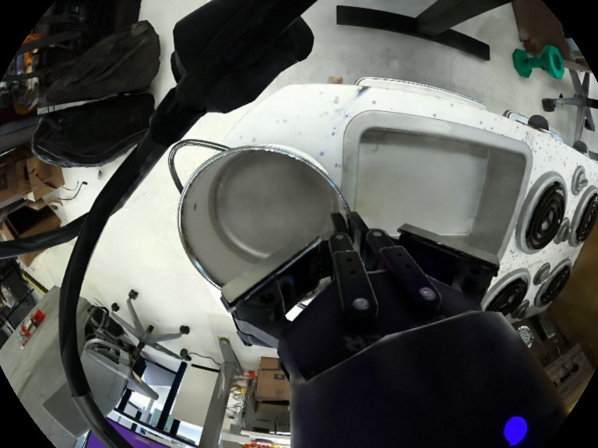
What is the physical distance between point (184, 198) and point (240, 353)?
1552mm

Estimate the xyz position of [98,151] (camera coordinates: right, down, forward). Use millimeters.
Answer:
(-659, -239, 516)

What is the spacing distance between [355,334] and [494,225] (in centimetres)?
31.3

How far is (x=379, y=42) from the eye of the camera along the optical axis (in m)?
0.544

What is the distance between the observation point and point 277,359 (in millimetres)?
1336

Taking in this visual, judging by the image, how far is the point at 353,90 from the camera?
0.166 m

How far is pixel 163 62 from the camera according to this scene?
1.923 ft

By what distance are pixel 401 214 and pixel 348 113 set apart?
0.168m

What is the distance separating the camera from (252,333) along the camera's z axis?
0.086 metres

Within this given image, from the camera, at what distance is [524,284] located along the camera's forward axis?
241mm

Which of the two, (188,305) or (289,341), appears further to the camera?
(188,305)

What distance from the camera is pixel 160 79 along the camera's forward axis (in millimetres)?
618

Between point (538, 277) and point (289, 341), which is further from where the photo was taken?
point (538, 277)

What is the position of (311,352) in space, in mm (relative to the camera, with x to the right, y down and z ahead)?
(4, 39, 62)

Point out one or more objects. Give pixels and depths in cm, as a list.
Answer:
- desk chair (99, 362): 87.5 cm
- backpack (60, 132): 37.5 cm

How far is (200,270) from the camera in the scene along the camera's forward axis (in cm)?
17.2

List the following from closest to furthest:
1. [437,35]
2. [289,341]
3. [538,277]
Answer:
[289,341], [538,277], [437,35]

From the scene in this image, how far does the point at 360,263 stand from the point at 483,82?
3.239 ft
